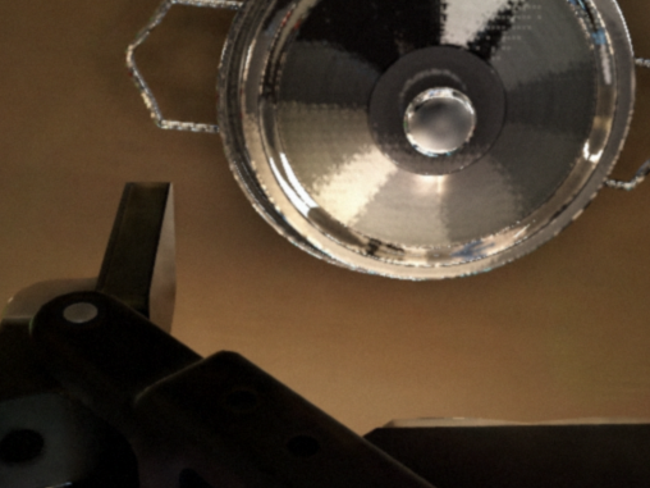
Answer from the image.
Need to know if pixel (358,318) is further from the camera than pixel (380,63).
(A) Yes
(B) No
(A)
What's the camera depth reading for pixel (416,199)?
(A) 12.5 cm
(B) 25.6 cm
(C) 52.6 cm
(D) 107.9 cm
(B)
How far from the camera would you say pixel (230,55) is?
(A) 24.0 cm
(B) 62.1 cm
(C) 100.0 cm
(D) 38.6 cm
(A)
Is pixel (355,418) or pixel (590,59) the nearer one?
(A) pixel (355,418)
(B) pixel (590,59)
(B)
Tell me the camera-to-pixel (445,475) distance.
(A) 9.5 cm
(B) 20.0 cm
(A)
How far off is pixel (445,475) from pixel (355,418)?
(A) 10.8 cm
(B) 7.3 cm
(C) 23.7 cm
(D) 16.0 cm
(C)
